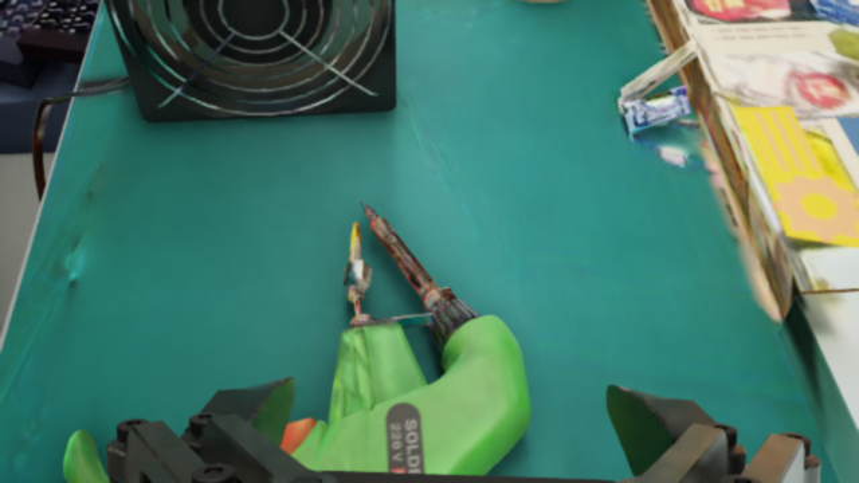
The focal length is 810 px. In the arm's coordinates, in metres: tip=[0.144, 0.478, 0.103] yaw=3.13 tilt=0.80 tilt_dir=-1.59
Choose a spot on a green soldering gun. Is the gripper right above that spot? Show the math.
Green soldering gun: pixel (483, 419)
Going straight down, the gripper lands at: (445, 436)
Offset right in the picture ~ 0.013 m
Offset up in the picture ~ 0.005 m
Picture right, in the arm's axes = (cos(yaw), sin(yaw)) = (cos(3.13), sin(3.13)) = (-1.000, 0.012)
Picture up, in the arm's axes = (-sin(yaw), cos(yaw)) = (-0.012, -1.000)
Move = offset right * picture right + offset up * picture up = 0.013 * (-1.000, 0.012) + 0.005 * (-0.012, -1.000) = (-0.013, -0.005) m
New position = tip + move = (0.144, 0.478) + (-0.013, -0.005) = (0.131, 0.473) m
Length of the move = sqrt((-0.013)**2 + (-0.005)**2) = 0.014 m
Lined up (within 0.02 m)? 0.014 < 0.02, so yes
